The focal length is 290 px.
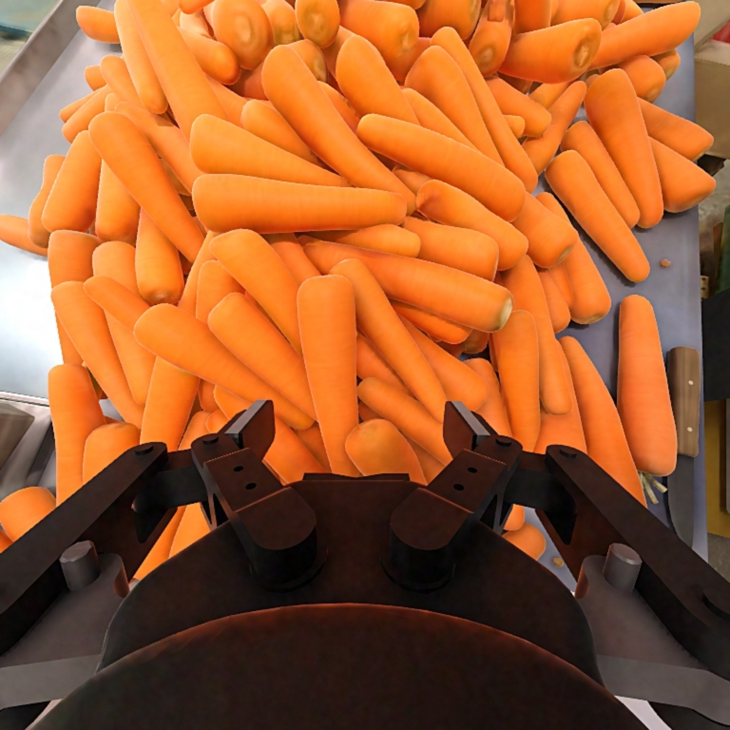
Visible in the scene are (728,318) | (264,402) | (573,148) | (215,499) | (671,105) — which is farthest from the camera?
(728,318)

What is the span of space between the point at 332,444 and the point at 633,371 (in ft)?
1.041

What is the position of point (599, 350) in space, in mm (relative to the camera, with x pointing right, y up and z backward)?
(276, 17, -342)

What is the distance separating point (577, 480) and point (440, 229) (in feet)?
0.812

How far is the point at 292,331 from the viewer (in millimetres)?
260

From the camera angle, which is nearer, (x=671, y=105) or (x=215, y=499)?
(x=215, y=499)

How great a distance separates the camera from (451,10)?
0.316 metres

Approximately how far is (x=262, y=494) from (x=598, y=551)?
0.081 m

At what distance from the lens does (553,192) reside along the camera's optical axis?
0.404 m

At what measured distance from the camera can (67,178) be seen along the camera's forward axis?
1.188ft

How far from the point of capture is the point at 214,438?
98 millimetres

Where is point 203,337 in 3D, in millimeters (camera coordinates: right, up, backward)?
(-136, 23, -245)

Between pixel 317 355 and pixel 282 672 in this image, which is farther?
pixel 317 355

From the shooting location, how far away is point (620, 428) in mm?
277

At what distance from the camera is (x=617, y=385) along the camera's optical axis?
1.044 ft

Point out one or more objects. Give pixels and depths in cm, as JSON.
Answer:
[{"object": "loose carrot", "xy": [643, 351], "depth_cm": 30.3}]

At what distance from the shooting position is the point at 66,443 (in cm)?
29.4

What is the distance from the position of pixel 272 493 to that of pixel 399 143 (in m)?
0.305
